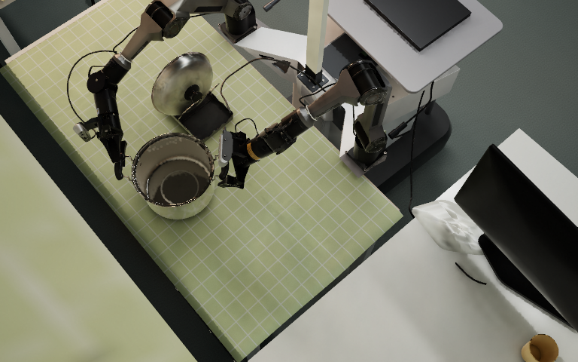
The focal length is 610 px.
Operator: What's the depth of the light brown cup seen at (x=547, y=348) in this frame (m)? A rough figure will do. Number only.
Robot: 1.6
Operator: Tell me which of the monitor seen at (x=533, y=243) and the translucent plastic bag seen at (x=438, y=212) is more distant from the lens.
Robot: translucent plastic bag
Operator: depth from camera for the silver pot lid seen at (x=186, y=73)
In m, please. A rough figure will do. Number only.
Robot: 1.7
Operator: Work out how far the surface at (x=451, y=296) is from the camera's viewpoint. In m, please. A rough figure will do. Number only.
Robot: 1.7
